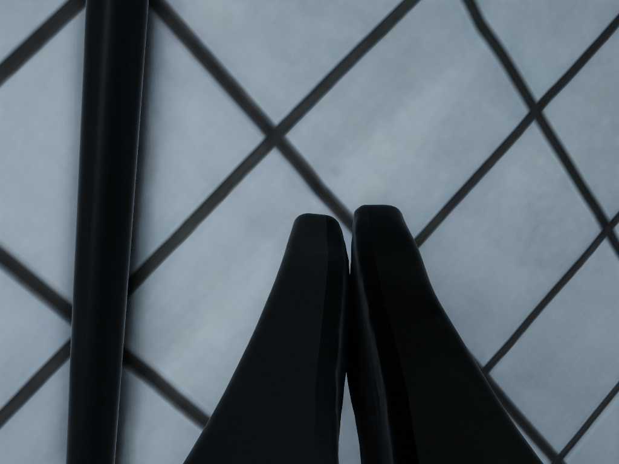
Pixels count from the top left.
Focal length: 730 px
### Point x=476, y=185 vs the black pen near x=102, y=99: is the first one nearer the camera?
No.

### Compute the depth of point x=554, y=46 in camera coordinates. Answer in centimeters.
15.5 cm.

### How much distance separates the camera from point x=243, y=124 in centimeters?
13.0 cm.

